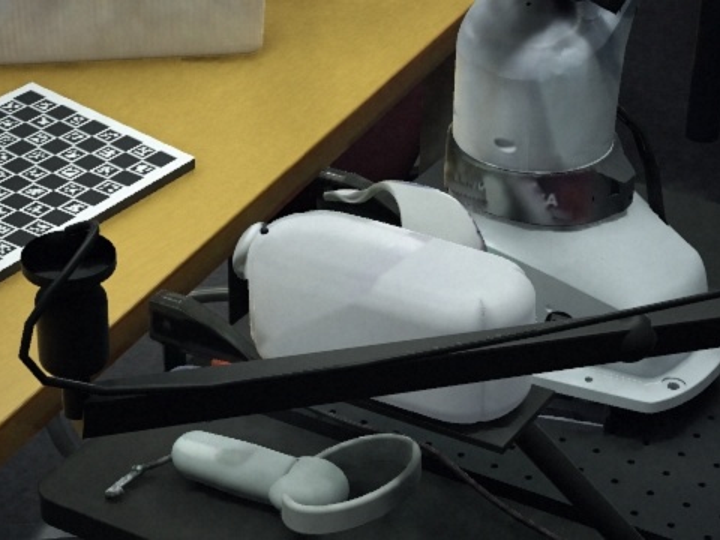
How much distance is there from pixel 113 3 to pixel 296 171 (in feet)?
0.806

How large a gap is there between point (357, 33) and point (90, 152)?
332 millimetres

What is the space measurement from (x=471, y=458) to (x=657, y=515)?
13.3cm

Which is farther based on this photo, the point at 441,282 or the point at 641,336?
the point at 441,282

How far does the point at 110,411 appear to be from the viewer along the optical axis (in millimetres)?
980

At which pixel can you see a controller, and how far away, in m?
[246,465], 1.331 m

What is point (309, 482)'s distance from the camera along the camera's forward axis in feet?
4.314

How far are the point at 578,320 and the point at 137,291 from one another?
0.517m

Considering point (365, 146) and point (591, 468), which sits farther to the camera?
point (365, 146)

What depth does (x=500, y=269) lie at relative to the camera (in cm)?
120.1

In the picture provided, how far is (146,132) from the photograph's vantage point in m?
1.698

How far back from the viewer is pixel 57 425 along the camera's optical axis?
7.912ft

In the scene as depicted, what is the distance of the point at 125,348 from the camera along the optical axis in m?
1.481

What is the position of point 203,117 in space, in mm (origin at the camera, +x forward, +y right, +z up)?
(1723, -133, 129)

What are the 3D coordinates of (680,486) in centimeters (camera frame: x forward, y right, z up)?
(134.2, 21.0, -14.2)

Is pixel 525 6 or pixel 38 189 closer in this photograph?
pixel 525 6

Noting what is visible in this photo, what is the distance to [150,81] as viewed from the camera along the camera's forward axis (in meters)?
1.776

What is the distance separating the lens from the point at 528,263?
137.0 centimetres
